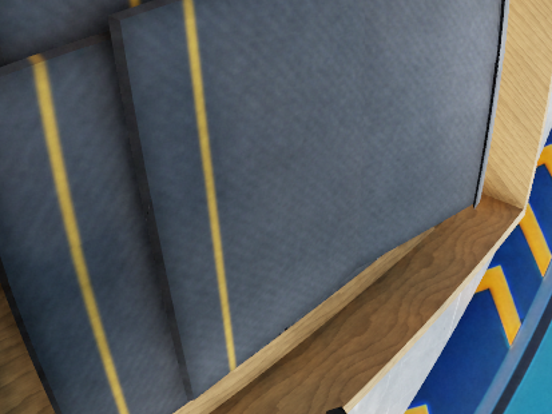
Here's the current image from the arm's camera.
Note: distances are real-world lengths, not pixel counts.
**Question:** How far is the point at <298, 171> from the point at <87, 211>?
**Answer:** 6.1 centimeters

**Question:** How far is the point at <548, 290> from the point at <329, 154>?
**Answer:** 44.2 centimeters

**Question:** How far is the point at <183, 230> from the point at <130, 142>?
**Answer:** 2.6 centimeters

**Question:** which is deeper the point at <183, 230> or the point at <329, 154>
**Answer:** the point at <329, 154>

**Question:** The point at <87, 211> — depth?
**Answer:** 9.8 centimeters

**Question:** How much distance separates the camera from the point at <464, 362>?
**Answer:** 49.5 centimeters

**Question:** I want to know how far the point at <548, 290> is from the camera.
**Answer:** 48.4 centimeters

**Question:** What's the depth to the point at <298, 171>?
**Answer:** 14.0 centimeters

